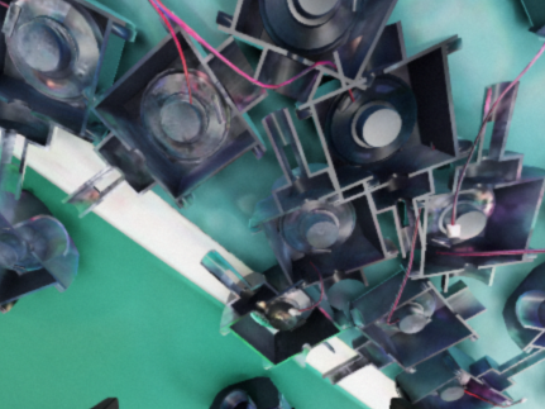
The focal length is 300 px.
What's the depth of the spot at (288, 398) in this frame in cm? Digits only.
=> 28.4
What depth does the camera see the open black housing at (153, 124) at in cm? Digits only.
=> 15.4
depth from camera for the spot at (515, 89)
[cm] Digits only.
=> 14.8
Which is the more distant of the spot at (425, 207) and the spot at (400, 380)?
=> spot at (400, 380)
